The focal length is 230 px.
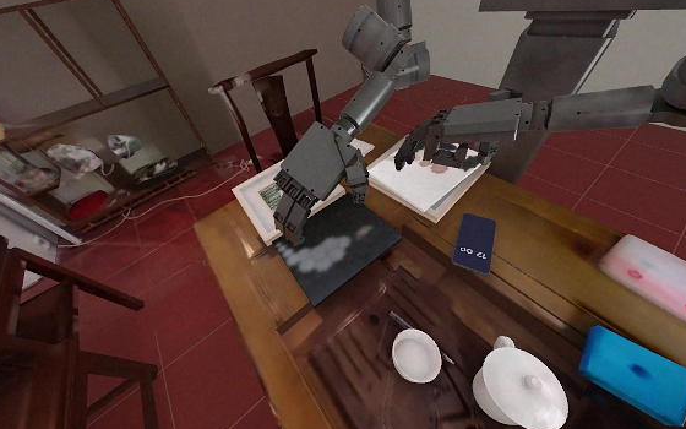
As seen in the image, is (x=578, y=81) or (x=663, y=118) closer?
(x=663, y=118)

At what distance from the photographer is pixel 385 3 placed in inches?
20.51

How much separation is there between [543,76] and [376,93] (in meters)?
0.402

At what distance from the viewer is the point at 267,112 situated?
0.915 metres

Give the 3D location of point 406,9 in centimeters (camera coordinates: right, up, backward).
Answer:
(13.4, 47.7, -52.5)

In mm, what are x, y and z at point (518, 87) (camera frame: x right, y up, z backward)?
(386, 291, -546)

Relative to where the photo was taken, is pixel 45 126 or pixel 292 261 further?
pixel 45 126

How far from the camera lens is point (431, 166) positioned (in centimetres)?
65.6

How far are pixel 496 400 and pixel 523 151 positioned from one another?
22.40 inches

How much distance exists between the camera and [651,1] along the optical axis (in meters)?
0.380

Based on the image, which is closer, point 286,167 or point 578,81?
point 286,167

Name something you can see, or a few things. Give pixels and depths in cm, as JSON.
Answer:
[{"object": "blue sponge", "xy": [610, 351], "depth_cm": 39.5}, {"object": "black rectangular slab", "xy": [339, 239], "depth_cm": 55.3}, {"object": "white lidded container", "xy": [529, 397], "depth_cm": 32.1}, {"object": "chair", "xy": [272, 106], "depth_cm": 91.6}, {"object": "shelf", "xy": [71, 113], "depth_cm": 124.5}]

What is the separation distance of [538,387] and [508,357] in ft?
0.150

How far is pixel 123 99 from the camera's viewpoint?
4.300 feet

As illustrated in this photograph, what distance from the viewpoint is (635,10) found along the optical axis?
1.312ft

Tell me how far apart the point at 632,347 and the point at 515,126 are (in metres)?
0.383

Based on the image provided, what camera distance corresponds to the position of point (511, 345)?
1.269 feet

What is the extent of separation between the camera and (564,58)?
478mm
